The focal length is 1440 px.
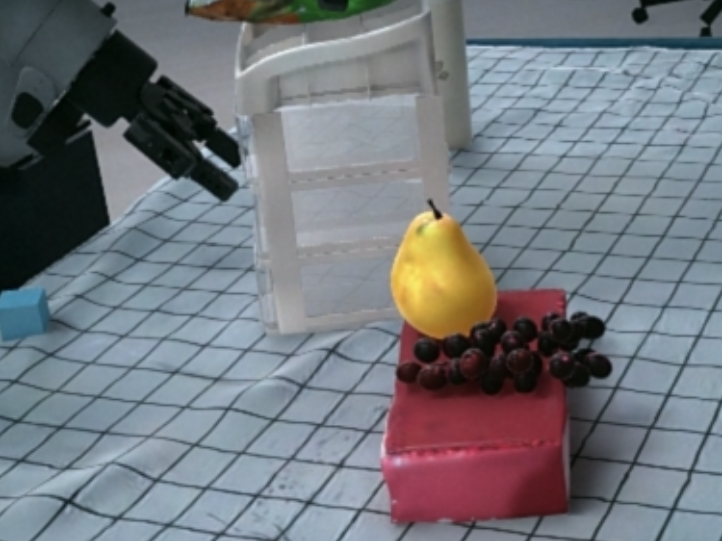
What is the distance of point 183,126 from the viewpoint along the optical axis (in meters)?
1.266

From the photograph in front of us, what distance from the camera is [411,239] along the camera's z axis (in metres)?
0.998

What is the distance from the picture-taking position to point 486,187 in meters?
1.436

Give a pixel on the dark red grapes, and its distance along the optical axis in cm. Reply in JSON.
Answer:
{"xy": [578, 372], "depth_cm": 91.2}

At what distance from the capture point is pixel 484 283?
999 mm

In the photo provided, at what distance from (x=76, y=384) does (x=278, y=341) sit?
0.160 m

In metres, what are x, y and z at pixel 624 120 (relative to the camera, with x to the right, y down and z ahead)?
(0.291, -0.166, 1.583)

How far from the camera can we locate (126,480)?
97.8 cm

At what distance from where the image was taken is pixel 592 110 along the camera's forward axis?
1621 mm

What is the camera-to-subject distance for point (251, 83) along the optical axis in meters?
1.085

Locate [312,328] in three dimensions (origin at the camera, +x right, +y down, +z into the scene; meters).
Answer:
(-0.039, 0.047, 1.165)

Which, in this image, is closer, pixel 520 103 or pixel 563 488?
pixel 563 488

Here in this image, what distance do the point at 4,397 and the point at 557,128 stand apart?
2.370ft

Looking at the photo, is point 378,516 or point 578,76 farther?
point 578,76

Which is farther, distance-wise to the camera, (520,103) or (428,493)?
(520,103)

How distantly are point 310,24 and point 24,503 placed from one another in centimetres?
46.4

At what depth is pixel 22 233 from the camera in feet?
5.546

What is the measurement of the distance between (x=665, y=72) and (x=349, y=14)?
2.291 ft

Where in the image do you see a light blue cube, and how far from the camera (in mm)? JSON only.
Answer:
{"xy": [25, 314], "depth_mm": 1199}

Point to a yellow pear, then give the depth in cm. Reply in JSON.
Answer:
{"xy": [428, 293], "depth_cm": 99.1}
